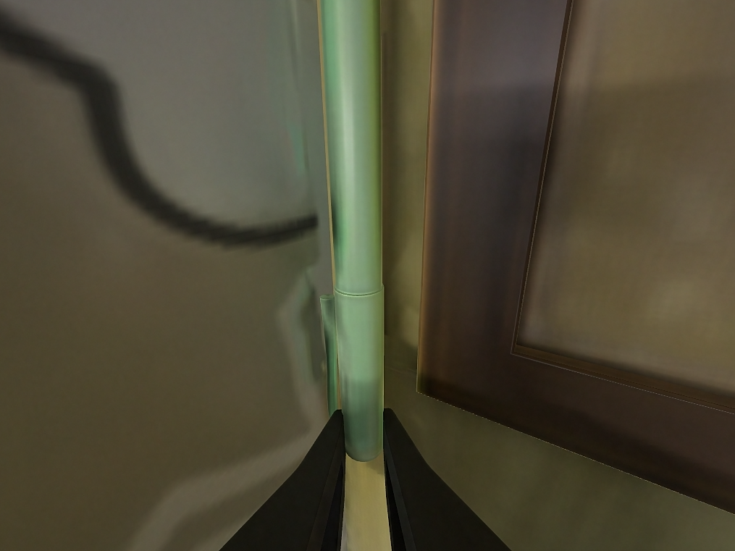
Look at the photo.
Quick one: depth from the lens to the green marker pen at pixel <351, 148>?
2.6 inches
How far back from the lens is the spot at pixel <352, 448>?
3.8 inches
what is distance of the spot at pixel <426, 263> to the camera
3.2 inches
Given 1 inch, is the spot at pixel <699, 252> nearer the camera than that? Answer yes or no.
no
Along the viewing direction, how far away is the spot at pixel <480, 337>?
3.1 inches
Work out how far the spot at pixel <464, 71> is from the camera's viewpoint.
2.5 inches
